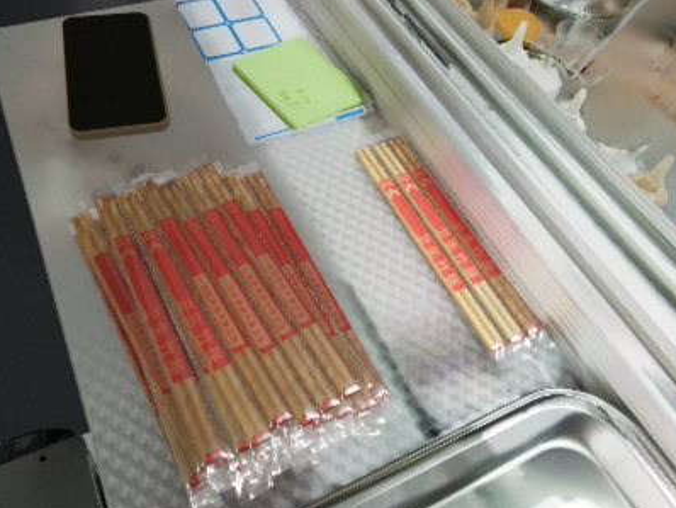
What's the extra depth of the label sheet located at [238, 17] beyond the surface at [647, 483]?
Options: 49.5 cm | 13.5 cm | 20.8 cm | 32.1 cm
20.8 cm
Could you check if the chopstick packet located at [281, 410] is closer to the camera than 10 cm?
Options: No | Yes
No
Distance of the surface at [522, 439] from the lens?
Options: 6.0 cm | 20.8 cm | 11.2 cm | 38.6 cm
38.6 cm
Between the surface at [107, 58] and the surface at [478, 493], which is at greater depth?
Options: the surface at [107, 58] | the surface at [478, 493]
the surface at [107, 58]
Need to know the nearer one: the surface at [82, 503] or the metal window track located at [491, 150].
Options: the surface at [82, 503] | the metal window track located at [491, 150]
the metal window track located at [491, 150]
